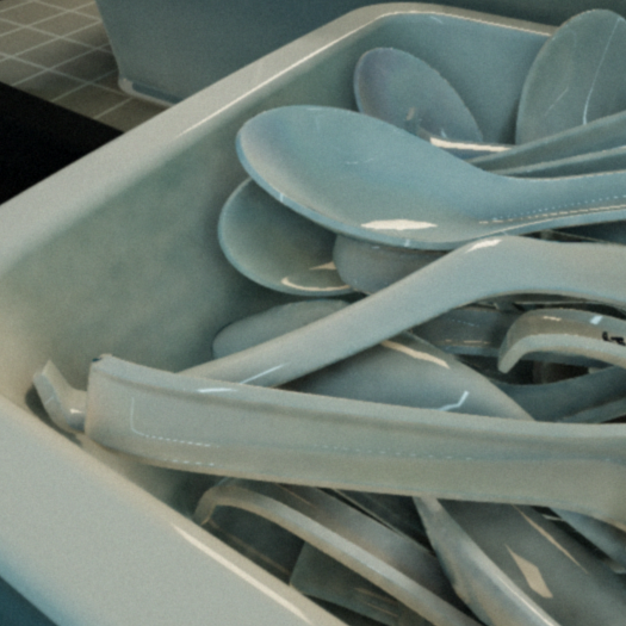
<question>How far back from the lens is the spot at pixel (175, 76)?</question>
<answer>31.2 cm.</answer>
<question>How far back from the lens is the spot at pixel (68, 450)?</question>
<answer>6.4 cm.</answer>
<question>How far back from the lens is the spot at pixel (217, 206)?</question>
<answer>13.8 cm.</answer>
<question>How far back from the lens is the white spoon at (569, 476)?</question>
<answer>9.4 cm.</answer>
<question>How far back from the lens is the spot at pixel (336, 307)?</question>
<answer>12.6 cm.</answer>
